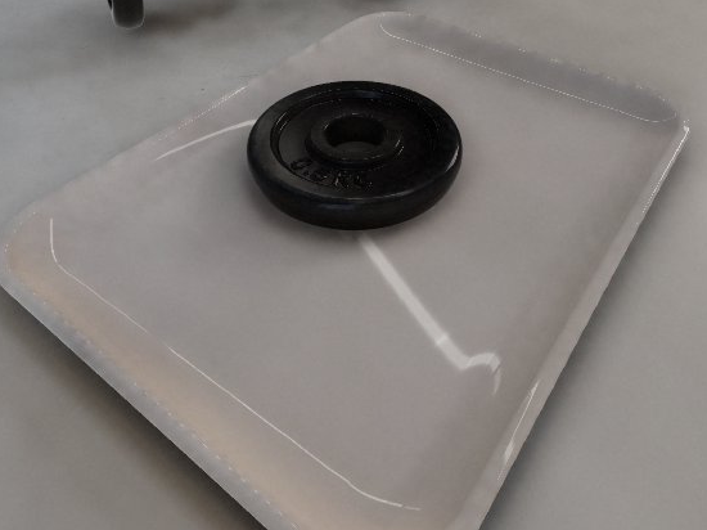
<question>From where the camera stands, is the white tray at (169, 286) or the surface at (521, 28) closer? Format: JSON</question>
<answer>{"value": "white tray at (169, 286)"}</answer>
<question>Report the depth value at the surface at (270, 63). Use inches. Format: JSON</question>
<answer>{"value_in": 12.0}</answer>
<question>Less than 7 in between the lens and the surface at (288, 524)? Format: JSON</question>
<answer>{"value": true}</answer>
